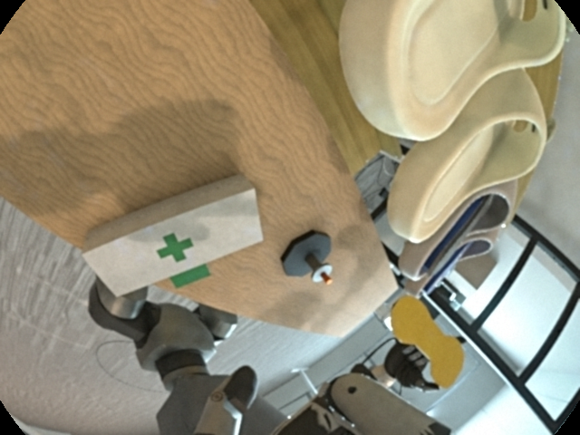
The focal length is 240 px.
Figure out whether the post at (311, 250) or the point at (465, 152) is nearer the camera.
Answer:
the point at (465, 152)
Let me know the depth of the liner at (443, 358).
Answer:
approximately 233 millimetres
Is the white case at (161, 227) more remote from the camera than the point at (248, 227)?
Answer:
nope
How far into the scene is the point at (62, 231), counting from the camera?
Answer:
approximately 133 millimetres
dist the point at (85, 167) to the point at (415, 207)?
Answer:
approximately 233 millimetres
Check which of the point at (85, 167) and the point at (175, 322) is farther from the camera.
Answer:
the point at (175, 322)
